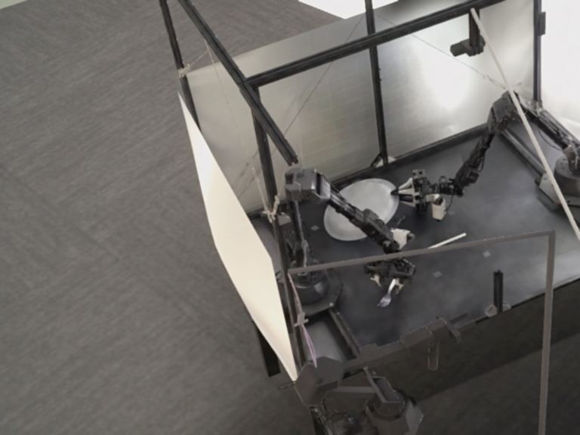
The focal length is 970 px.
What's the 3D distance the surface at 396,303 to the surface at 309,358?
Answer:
Looks like 0.32 meters.
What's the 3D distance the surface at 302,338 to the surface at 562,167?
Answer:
Looks like 1.08 meters.
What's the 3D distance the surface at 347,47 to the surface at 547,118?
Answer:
Looks like 1.54 meters.
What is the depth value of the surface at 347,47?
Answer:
Roughly 2.04 meters.
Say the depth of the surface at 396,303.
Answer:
The depth is 2.88 meters.
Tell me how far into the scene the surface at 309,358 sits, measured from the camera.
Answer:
The surface at 309,358 sits about 2.78 meters away.
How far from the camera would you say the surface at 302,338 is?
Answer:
Its depth is about 2.54 meters.
